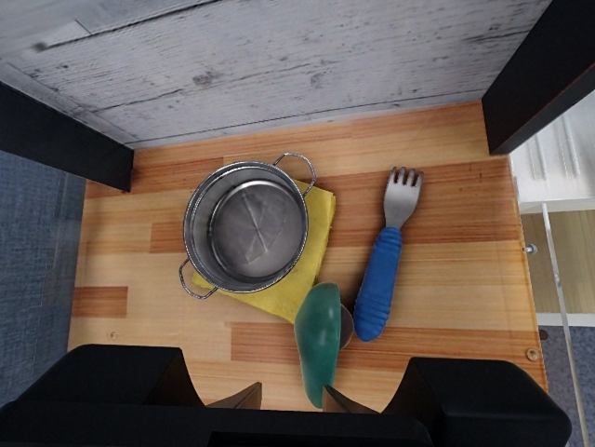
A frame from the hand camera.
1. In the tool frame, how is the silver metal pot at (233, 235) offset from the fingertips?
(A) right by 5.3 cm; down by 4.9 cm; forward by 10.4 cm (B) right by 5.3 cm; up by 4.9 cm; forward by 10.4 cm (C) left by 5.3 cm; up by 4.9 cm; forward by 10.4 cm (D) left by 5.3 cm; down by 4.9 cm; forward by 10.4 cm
(C) left by 5.3 cm; up by 4.9 cm; forward by 10.4 cm
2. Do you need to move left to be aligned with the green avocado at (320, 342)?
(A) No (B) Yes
(A) No
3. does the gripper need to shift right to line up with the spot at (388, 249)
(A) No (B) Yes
(B) Yes
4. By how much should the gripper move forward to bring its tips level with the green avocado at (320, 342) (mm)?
19 mm
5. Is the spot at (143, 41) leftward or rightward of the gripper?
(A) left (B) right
(A) left
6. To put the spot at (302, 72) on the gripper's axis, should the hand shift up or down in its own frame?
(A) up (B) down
(A) up
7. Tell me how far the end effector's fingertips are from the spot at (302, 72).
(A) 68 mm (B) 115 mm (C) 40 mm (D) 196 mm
(D) 196 mm
